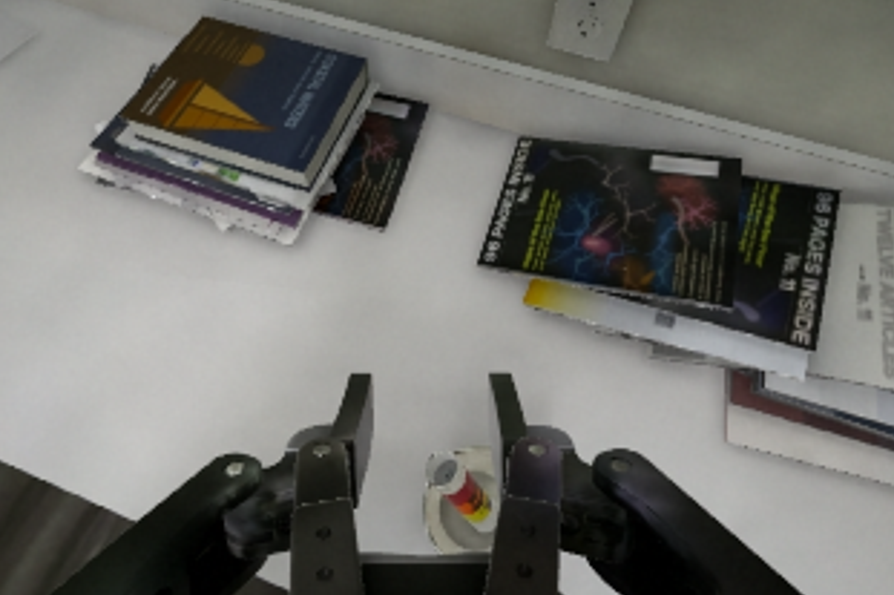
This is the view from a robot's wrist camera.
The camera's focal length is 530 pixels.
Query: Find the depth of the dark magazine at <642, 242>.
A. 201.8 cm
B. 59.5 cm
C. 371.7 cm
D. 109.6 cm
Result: B.
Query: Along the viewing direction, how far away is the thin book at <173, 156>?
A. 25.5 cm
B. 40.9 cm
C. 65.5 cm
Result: C.
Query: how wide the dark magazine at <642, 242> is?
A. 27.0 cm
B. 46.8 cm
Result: A.
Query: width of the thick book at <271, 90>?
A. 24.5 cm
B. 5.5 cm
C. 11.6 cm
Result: A.
